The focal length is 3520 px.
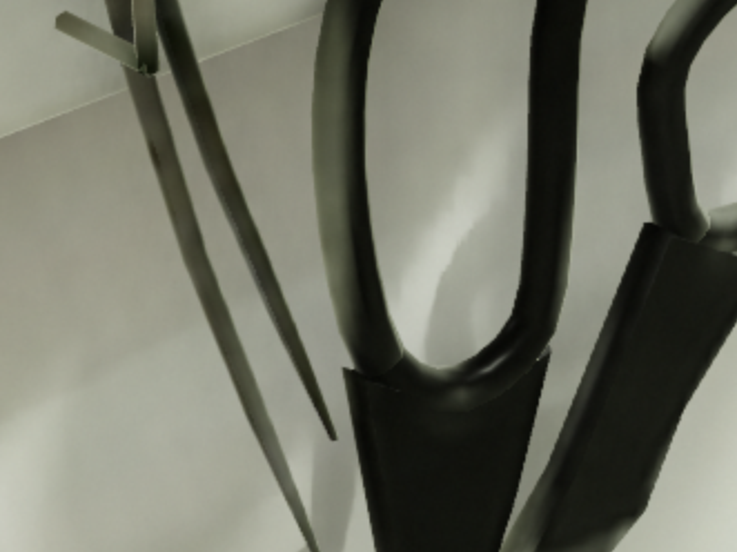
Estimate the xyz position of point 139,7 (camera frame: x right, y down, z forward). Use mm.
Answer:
(-26, -31, 406)

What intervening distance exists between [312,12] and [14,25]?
45 millimetres

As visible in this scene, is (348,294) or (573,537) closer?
(348,294)

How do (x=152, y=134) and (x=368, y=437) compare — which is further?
(x=368, y=437)

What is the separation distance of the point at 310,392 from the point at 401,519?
0.110ft

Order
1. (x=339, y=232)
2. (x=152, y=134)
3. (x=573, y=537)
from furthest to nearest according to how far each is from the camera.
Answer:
(x=573, y=537)
(x=339, y=232)
(x=152, y=134)

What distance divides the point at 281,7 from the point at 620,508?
0.10 m

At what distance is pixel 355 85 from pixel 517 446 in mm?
68

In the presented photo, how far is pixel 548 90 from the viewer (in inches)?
18.55

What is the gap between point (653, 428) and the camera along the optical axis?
1.662ft

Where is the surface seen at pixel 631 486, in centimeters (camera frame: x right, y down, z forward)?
(3.8, 3.0, 50.8)

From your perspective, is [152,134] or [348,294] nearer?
[152,134]

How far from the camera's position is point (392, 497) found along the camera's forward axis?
1.569 feet

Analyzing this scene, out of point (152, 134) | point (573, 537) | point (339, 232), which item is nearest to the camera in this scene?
point (152, 134)

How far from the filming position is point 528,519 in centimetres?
50.1

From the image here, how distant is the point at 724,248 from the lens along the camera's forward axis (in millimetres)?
503

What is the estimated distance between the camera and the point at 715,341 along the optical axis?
1.669 feet

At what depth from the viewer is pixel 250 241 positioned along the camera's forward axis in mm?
439

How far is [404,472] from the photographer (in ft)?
1.57

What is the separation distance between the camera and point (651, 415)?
50.5cm

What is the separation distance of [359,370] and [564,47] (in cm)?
5.1

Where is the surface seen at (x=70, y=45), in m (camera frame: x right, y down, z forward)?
(-0.036, -0.028, 0.425)
